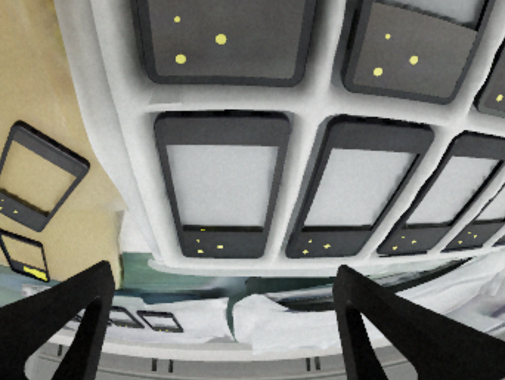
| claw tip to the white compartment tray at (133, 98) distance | 9.4 cm |
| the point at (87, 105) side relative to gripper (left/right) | left |
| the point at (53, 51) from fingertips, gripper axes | left by 10.8 cm; up by 8.9 cm; forward by 8.8 cm |
